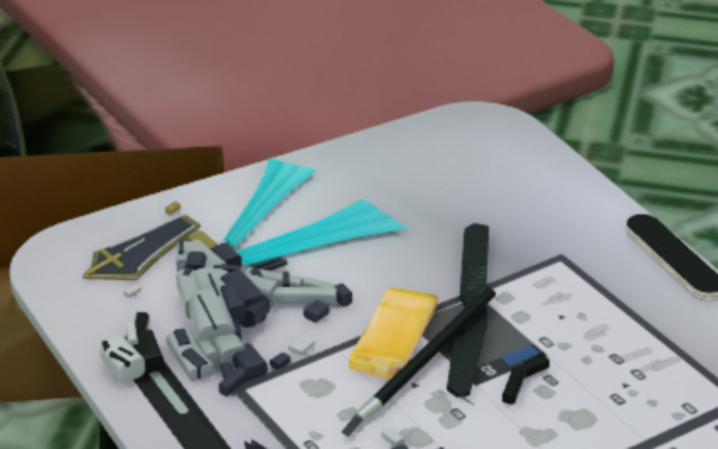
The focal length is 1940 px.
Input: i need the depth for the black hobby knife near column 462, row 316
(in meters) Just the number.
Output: 1.26
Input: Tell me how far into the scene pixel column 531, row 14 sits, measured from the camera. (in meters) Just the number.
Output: 2.14
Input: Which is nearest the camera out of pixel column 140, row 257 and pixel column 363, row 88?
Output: pixel column 140, row 257
